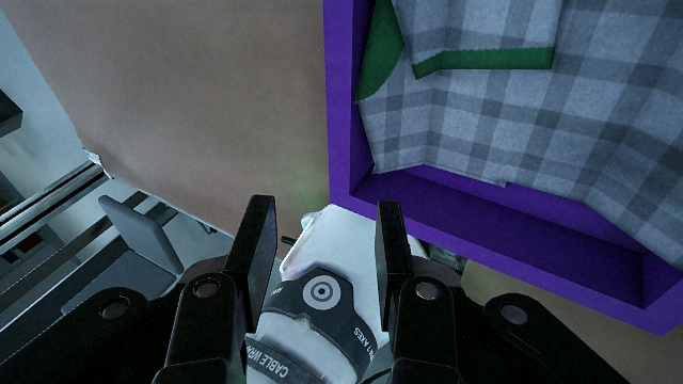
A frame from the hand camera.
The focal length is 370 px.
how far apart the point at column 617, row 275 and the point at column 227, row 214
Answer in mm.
546 mm

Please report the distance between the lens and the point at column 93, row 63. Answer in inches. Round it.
21 in

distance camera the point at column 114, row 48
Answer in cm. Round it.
49 cm

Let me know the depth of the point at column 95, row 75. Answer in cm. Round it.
56 cm

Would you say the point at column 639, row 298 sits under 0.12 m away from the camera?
no

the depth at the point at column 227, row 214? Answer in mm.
642 mm

